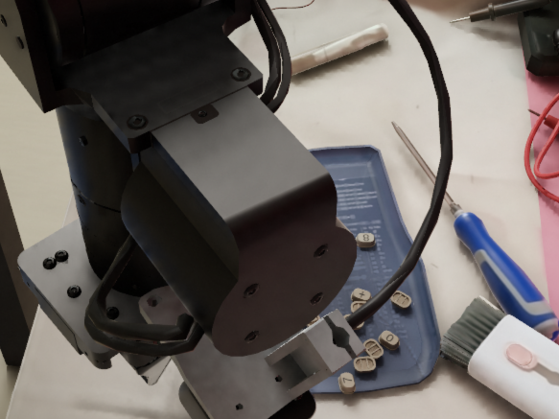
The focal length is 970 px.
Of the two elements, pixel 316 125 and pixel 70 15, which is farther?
pixel 316 125

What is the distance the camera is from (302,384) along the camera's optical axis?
38.0cm

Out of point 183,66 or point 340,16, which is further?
point 340,16

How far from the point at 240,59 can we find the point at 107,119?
0.048 m

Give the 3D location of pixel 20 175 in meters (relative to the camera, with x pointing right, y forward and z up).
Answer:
(-0.348, 1.297, 0.045)

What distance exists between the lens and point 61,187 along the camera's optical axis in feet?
4.227

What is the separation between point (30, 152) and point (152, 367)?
0.952m

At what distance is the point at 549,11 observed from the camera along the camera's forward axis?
66.9 centimetres

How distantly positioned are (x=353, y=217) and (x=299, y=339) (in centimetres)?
21.3

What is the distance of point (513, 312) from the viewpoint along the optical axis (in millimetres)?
534

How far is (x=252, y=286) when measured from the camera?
29.2 centimetres

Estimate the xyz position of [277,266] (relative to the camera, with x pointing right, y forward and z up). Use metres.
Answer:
(-0.001, 0.294, -0.017)

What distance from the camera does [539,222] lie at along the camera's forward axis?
0.586 metres

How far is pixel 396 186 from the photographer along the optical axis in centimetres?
59.8

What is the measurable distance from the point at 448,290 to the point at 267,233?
0.972 ft

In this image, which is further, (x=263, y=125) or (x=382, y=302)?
(x=382, y=302)

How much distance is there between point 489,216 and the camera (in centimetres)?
58.8
